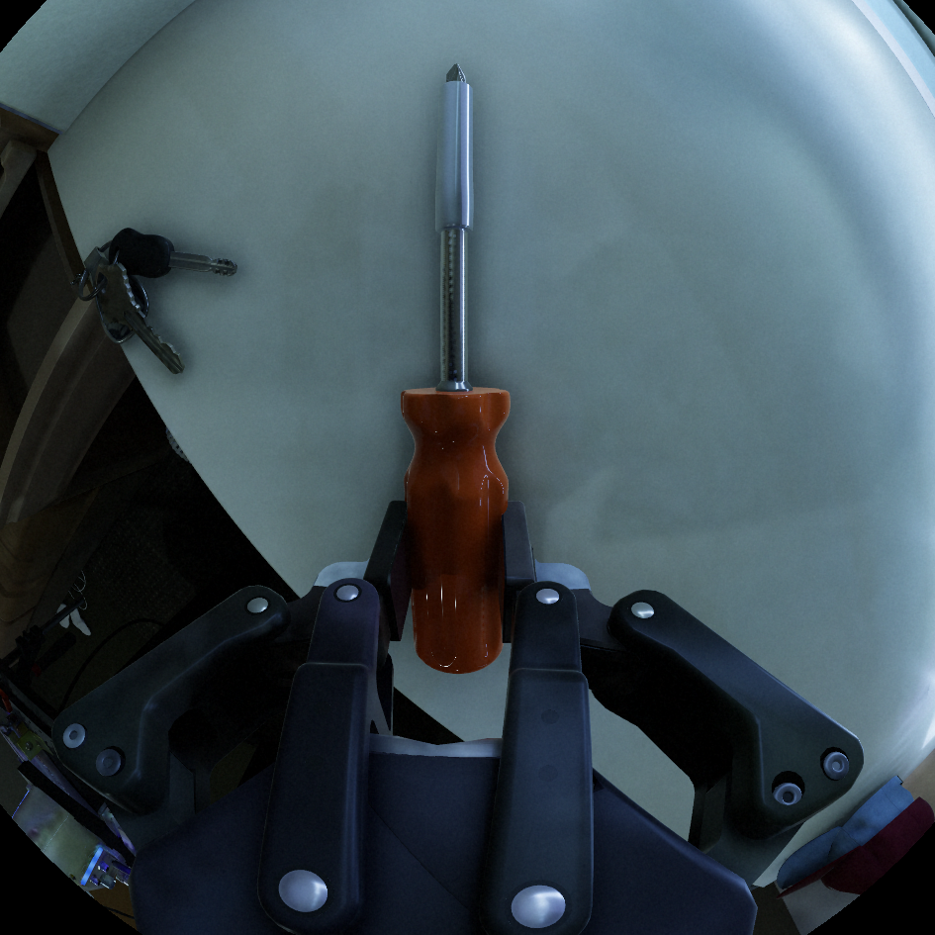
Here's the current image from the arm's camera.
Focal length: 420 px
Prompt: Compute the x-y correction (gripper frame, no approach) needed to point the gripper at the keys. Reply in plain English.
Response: Jog 118 mm to the left and 80 mm up.

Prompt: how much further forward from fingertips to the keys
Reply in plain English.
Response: 10 mm forward.

